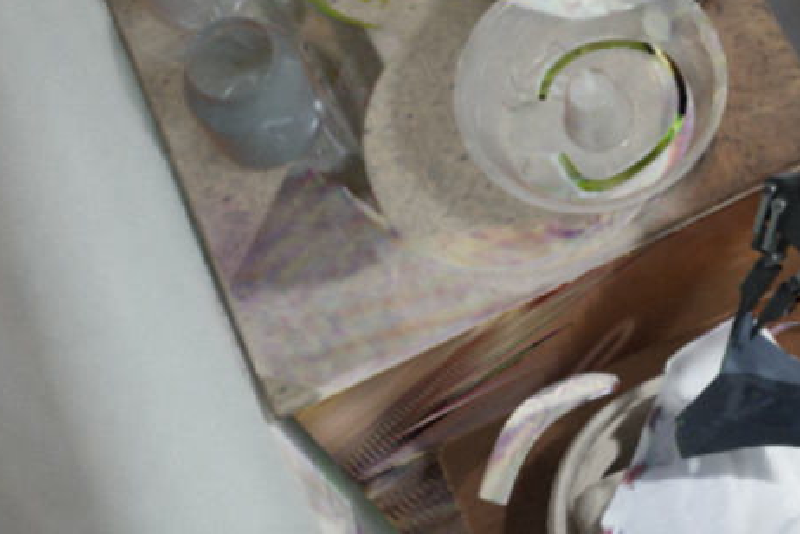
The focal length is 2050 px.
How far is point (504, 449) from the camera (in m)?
1.664
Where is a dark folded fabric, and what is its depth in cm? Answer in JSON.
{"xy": [750, 382], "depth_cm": 153.1}
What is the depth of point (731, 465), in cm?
166.1
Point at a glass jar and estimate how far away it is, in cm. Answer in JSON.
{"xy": [239, 82], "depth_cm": 177.5}
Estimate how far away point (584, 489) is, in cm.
171.0
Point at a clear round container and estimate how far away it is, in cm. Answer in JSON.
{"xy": [503, 70], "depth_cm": 170.8}
